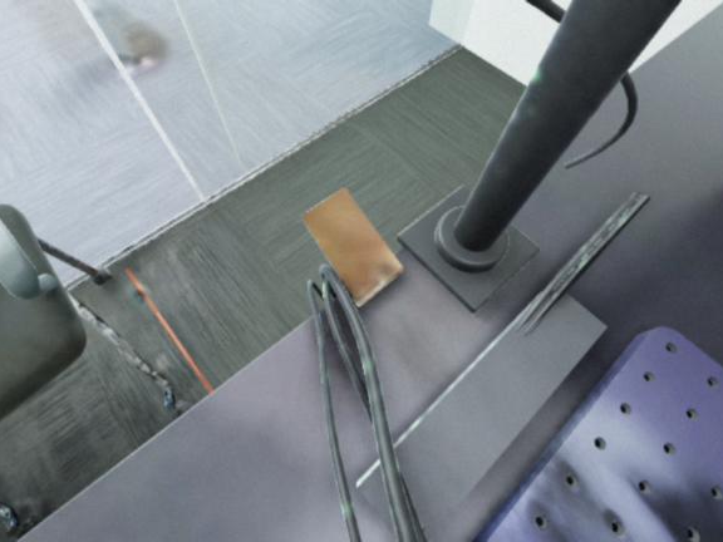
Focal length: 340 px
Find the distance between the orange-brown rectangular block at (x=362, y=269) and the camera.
approx. 22.1 cm
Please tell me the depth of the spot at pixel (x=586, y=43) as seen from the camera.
approx. 10.6 cm
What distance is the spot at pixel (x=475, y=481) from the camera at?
approx. 16.4 cm
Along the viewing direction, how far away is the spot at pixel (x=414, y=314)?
approx. 21.7 cm
